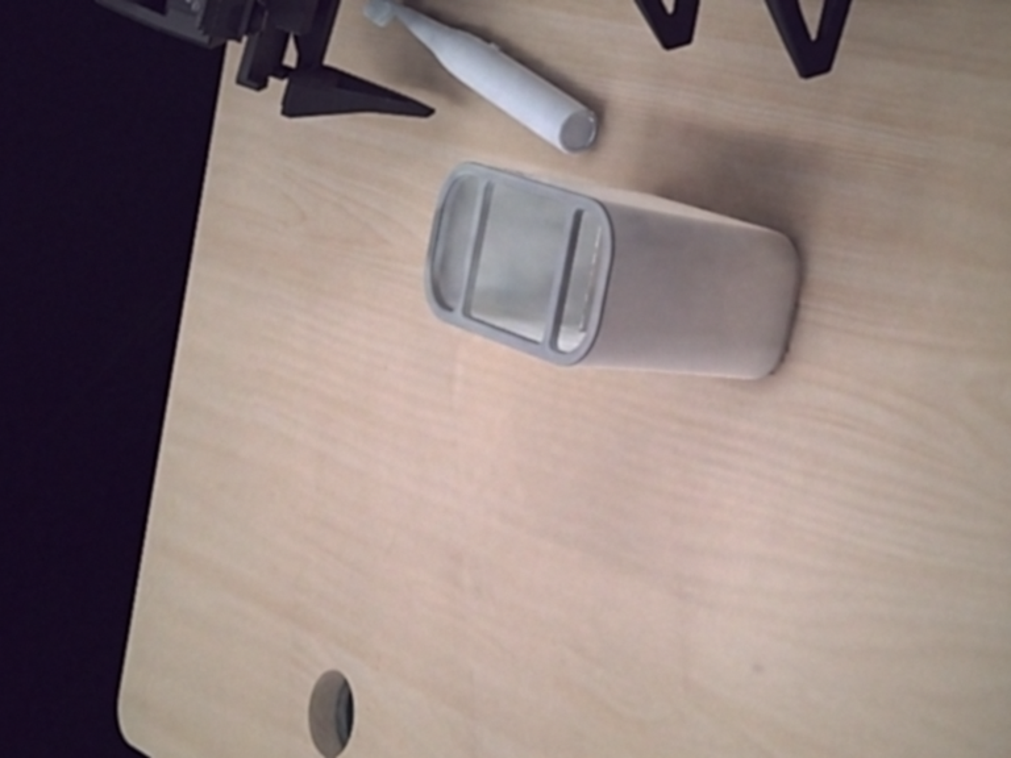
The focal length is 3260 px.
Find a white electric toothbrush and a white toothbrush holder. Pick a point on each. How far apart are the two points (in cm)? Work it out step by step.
White electric toothbrush: at (523, 84), depth ~ 168.4 cm
White toothbrush holder: at (595, 257), depth ~ 158.1 cm
Difference across the image ~ 9.9 cm
Depth difference = 168.4 - 158.1 = 10.3 cm
Straight-line distance = sqrt(difference across the image**2 + depth difference**2) = sqrt(9.9**2 + 10.3**2) = 14.3 cm
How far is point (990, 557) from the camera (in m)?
1.394
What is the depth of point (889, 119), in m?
1.474
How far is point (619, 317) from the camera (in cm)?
146.1
